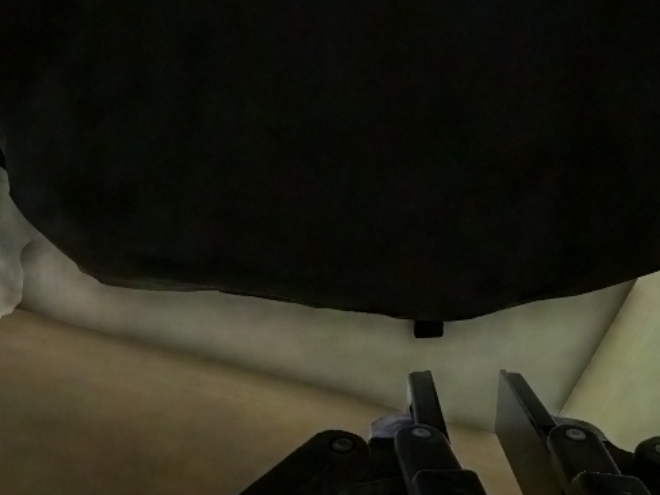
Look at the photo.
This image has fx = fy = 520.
How far away from the viewer does point x=248, y=152 sit?
A) 4 cm
B) 8 cm
C) 24 cm
D) 14 cm
D) 14 cm
How far away from the viewer does point x=2, y=219 sit?
A) 13 cm
B) 19 cm
B) 19 cm
How far away from the viewer does point x=162, y=14 sit?
A) 7 cm
B) 25 cm
C) 3 cm
D) 13 cm
D) 13 cm
How far away from the viewer does point x=417, y=441 sit?
A) 11 cm
B) 7 cm
A) 11 cm
How far away from the viewer does point x=146, y=246 sit?
A) 8 cm
B) 5 cm
C) 15 cm
C) 15 cm
How far away from the viewer does point x=543, y=256 sit?
A) 51 cm
B) 9 cm
C) 28 cm
D) 16 cm
D) 16 cm
What is the depth value of point x=260, y=141?
A) 7 cm
B) 13 cm
B) 13 cm
Work out how far point x=248, y=152 is from point x=2, y=219.
A) 21 cm
B) 82 cm
C) 42 cm
D) 11 cm
D) 11 cm
